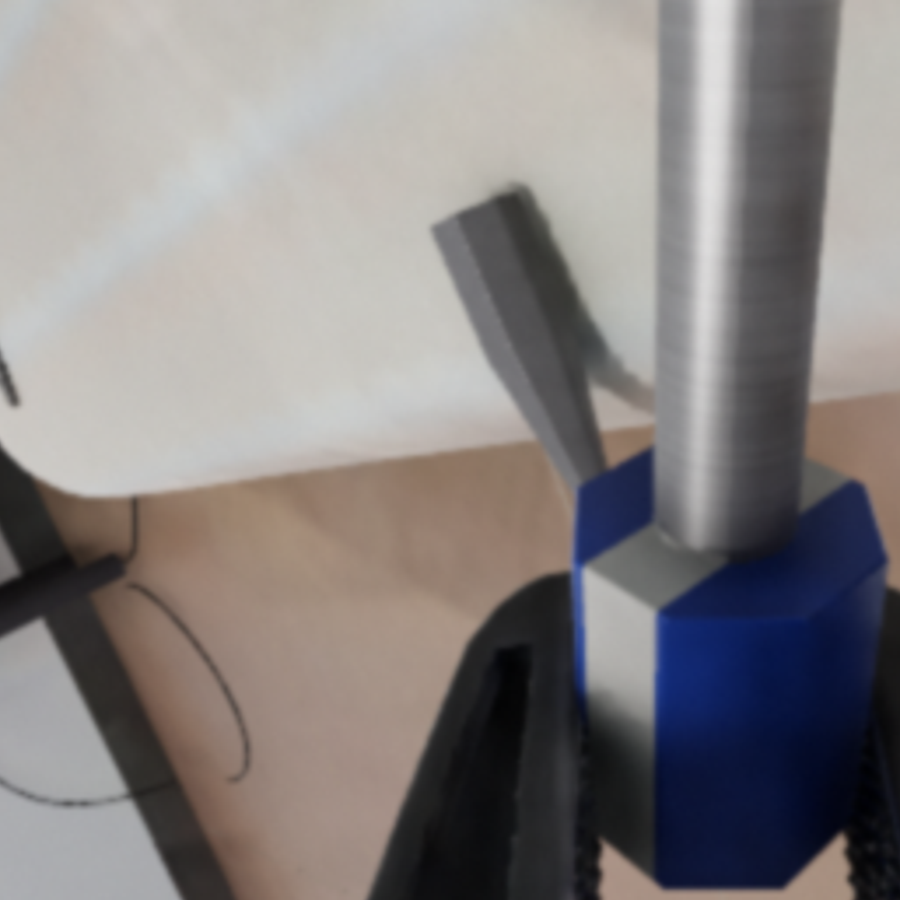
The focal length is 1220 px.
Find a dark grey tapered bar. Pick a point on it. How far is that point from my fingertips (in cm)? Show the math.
Where the fingertips would meet: pixel (712, 642), depth ≈ 9.3 cm
Dark grey tapered bar: pixel (544, 369), depth ≈ 25.0 cm
Forward = object depth - fingertip depth = 25.0 - 9.3 = 15.7 cm
Right of the fingertips ≈ -2.2 cm
Down from the fingertips ≈ -2.8 cm
Total distance = sqrt(forward^2 + right^2 + down^2) = sqrt(15.7^2 + (-2.2)^2 + (-2.8)^2) = 16.1 cm
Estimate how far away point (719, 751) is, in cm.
7.3
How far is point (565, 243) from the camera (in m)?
0.25
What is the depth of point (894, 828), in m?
0.07
